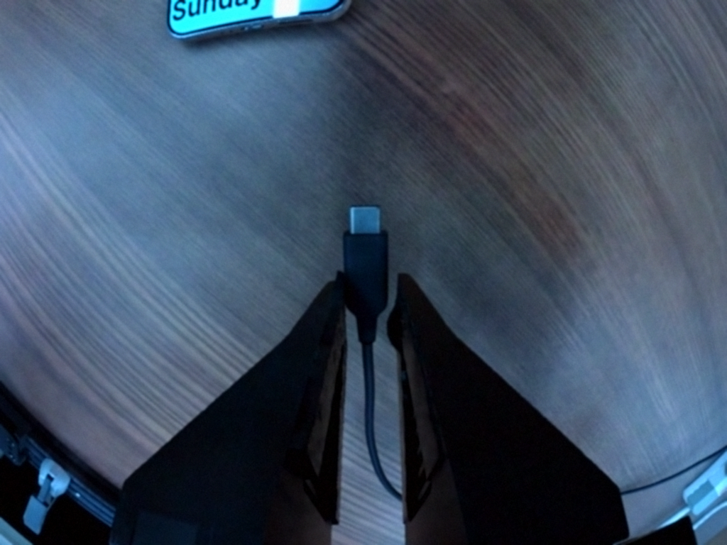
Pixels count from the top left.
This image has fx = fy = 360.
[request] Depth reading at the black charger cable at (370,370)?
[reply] 109 mm
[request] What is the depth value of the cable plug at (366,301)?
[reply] 100 mm
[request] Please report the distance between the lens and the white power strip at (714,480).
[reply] 186 mm
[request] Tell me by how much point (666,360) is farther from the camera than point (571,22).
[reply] 53 mm
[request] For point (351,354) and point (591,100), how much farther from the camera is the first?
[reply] 43 mm
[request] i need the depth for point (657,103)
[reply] 107 mm
